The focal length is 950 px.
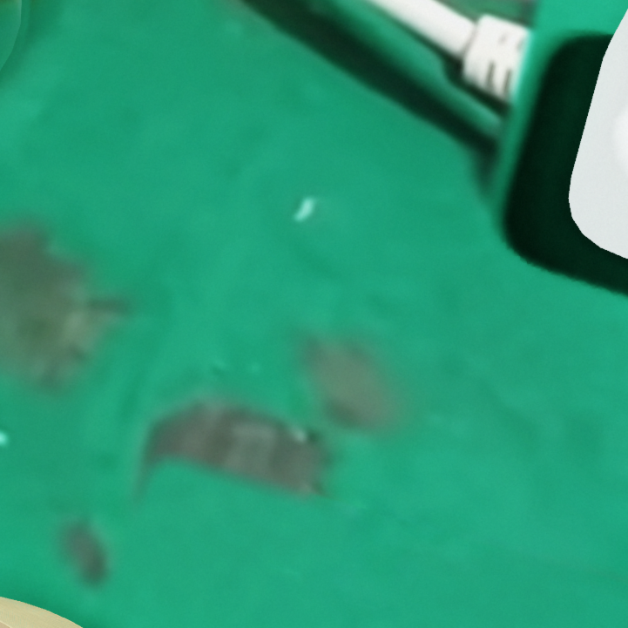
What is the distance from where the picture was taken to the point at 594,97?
169 mm

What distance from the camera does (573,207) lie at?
16.2 cm

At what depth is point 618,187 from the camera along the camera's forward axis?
0.145 m

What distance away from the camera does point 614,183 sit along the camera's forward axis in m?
0.146

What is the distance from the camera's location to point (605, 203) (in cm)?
15.1

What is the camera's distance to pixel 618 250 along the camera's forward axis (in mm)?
160

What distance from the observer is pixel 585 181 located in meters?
0.155
